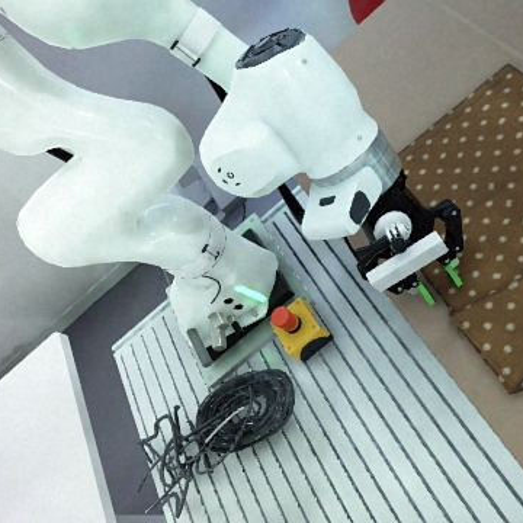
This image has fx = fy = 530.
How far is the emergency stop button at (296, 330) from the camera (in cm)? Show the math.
Physical span ≈ 7.6 cm
Edges: (280, 342), (319, 316)
Span in pixels = √((319 − 280)² + (342 − 316)²) = 47 px
Depth = focal length × physical span / span in pixels = 530 × 7.6 / 47 = 85.7 cm
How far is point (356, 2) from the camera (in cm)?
163.5
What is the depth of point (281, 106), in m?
0.475
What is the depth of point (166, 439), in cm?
94.6
